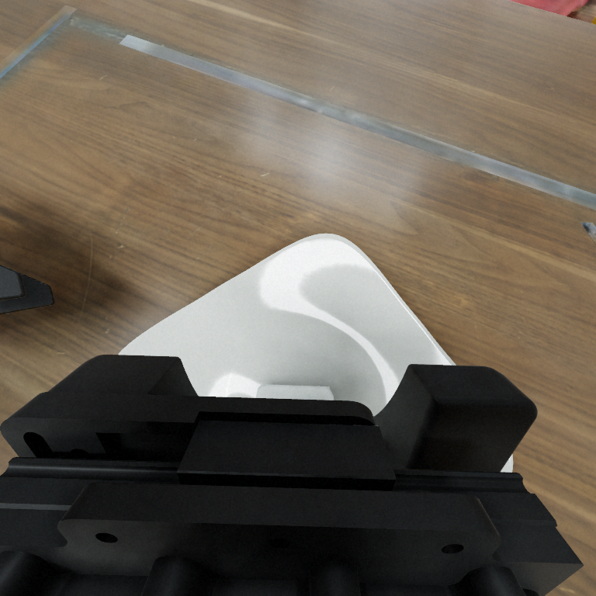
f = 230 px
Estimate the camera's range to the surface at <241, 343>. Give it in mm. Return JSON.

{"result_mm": 176}

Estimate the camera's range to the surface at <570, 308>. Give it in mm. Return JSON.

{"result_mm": 190}

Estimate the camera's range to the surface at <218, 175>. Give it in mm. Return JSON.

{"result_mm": 224}

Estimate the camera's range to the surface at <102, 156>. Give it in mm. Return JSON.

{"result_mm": 229}

